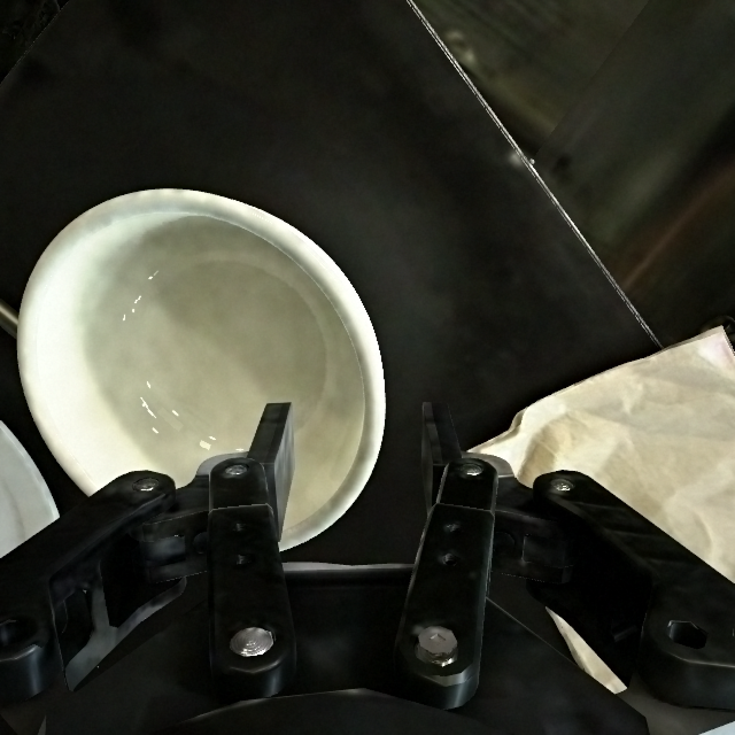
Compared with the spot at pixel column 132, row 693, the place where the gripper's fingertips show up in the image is higher.
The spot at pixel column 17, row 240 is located 19.2 cm from the end effector's fingertips.
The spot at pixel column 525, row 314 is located 9.6 cm from the end effector's fingertips.
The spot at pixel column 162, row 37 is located 16.8 cm from the end effector's fingertips.
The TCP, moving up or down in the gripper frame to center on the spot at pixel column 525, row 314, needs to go 1.5 cm up.
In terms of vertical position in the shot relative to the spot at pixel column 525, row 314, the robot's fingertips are further down.
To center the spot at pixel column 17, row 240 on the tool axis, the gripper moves 14.9 cm left and 3.5 cm up.
